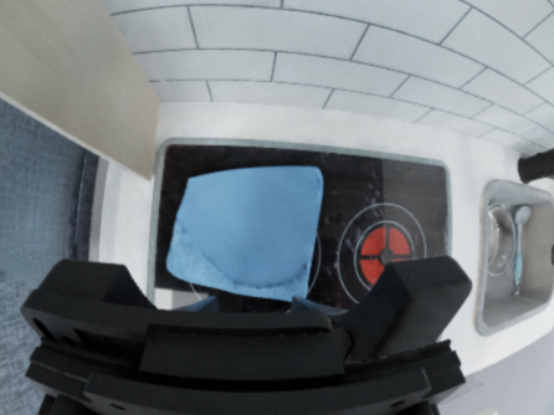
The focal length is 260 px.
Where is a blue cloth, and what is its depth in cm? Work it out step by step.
Position in the image: (265, 216)
Edge pixels: (176, 214), (315, 236)
Span in pixels = sqrt((315 - 176)**2 + (236 - 214)**2) = 141 px
Real span ~ 10.6 cm
Depth = focal length * real span / span in pixels = 260 * 10.6 / 141 = 19.5 cm
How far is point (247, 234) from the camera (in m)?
0.192
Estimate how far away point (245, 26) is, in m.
0.125
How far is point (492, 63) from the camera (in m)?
0.101
